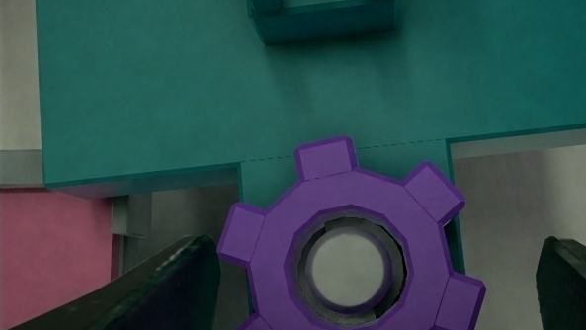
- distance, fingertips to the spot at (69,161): 7.1 centimeters.
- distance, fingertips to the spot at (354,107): 3.1 centimeters.
